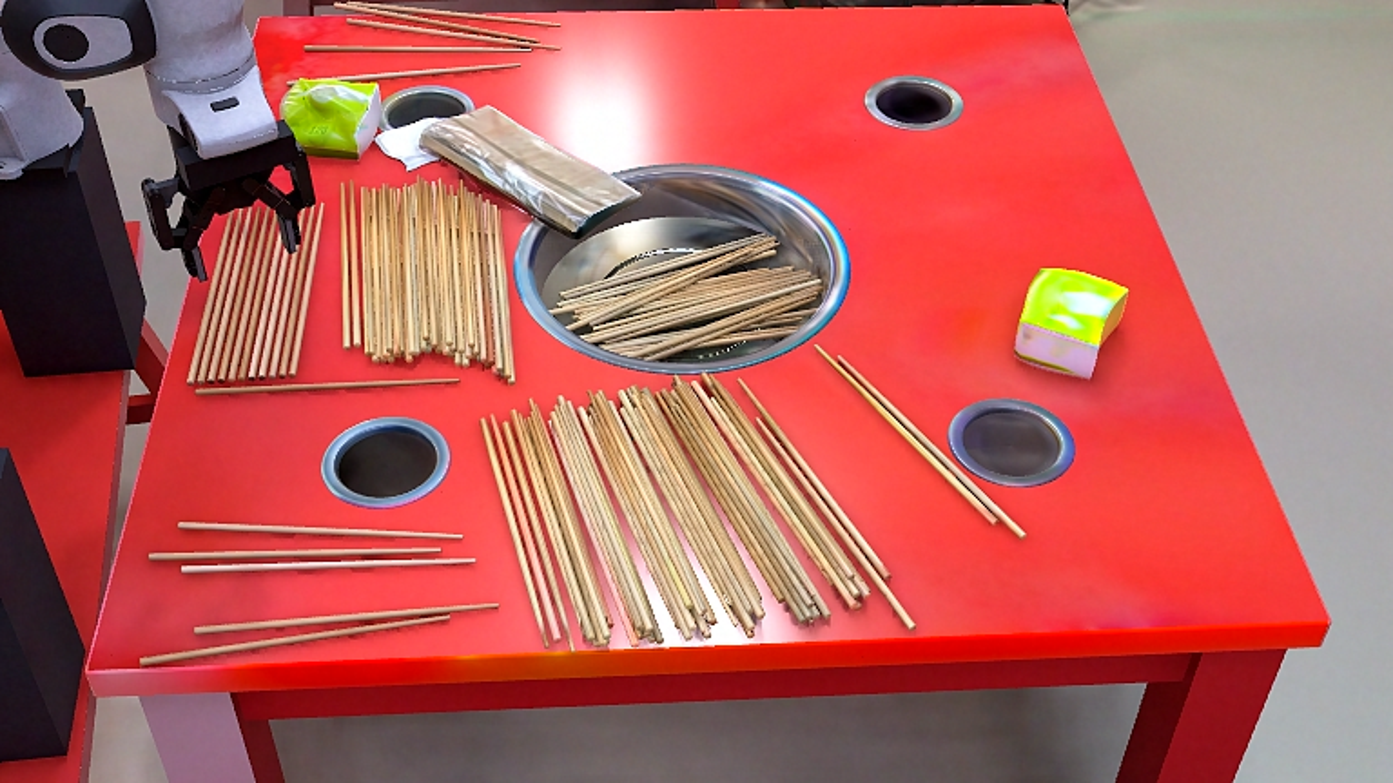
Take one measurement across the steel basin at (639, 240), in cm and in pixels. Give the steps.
Physical size ≈ 37.4 cm
Opposite edges: (513, 269), (850, 269)
Size in pixels = 850 − 513 = 337 px
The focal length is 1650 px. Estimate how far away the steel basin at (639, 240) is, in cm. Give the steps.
Distance from the camera = focal length × physical size ÷ size in pixels = 1650 × 37.4 ÷ 337 = 183.1 cm
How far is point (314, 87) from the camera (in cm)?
197.3
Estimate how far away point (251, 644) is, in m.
1.430
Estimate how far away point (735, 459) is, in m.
1.604
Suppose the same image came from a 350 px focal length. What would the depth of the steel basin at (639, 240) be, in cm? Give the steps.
Distance from the camera = focal length × physical size ÷ size in pixels = 350 × 37.4 ÷ 337 = 38.8 cm
